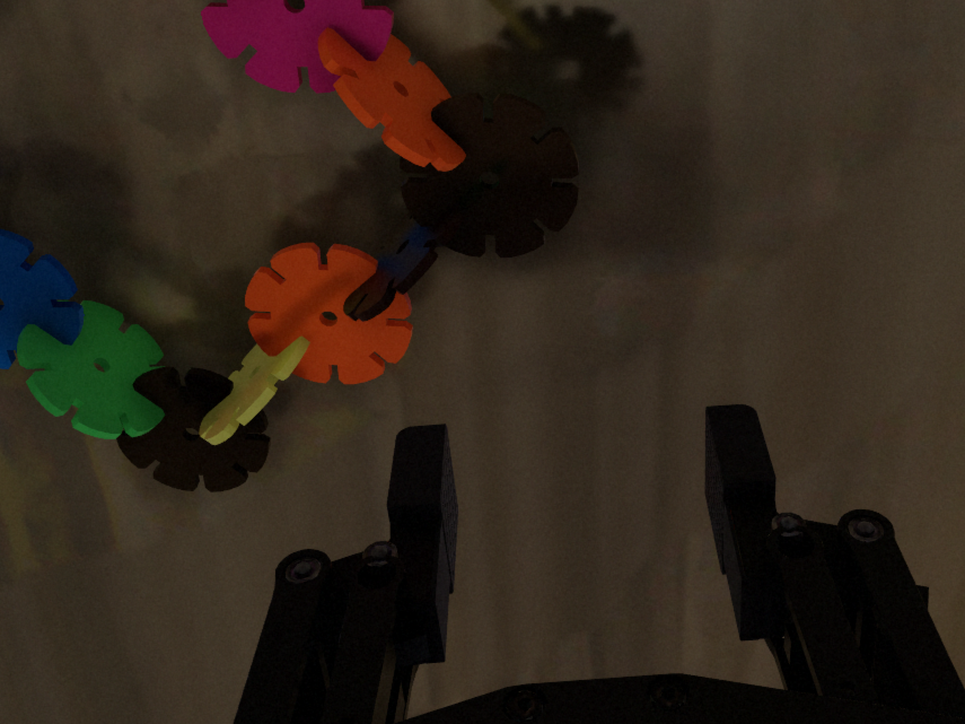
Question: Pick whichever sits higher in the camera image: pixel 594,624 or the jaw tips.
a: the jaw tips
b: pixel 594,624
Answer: a

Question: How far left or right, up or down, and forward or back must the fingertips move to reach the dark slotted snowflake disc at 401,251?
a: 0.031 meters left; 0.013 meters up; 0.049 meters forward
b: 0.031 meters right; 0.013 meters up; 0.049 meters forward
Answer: a

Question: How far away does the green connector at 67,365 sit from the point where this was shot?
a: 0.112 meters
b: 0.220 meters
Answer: b

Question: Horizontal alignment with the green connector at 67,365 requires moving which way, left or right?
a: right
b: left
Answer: b

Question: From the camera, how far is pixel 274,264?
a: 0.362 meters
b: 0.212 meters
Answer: b

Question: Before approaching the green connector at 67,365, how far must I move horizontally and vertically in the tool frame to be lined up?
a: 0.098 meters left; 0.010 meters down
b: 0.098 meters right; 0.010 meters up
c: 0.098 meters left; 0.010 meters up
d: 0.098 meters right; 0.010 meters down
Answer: a

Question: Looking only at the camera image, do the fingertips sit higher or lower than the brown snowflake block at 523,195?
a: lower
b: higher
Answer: a

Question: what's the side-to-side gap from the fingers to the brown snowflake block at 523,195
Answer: 0.008 meters left

